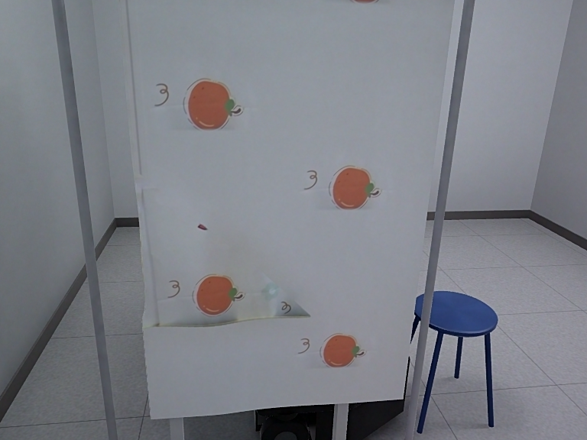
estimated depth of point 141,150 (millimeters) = 1036
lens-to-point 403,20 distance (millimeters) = 1021
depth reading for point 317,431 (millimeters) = 1661
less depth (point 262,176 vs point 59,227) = point 262,176
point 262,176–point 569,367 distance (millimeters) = 1980
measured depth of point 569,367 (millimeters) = 2263
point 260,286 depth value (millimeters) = 1199
